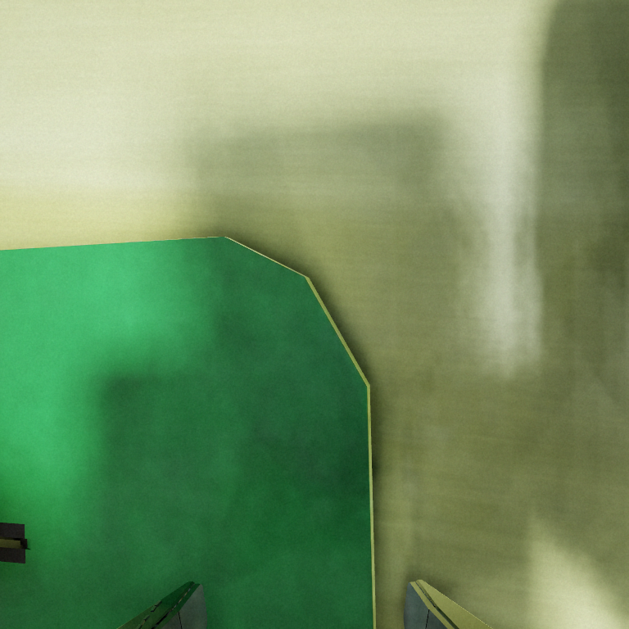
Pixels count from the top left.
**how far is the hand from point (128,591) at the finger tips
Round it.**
4 centimetres

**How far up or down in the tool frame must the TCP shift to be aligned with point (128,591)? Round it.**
2 centimetres down

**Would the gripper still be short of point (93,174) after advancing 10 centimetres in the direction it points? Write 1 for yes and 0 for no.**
0

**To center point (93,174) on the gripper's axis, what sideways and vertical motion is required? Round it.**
5 centimetres left; 6 centimetres up

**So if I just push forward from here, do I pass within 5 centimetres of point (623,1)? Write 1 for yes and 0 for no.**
0

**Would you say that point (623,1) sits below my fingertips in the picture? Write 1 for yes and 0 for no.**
0

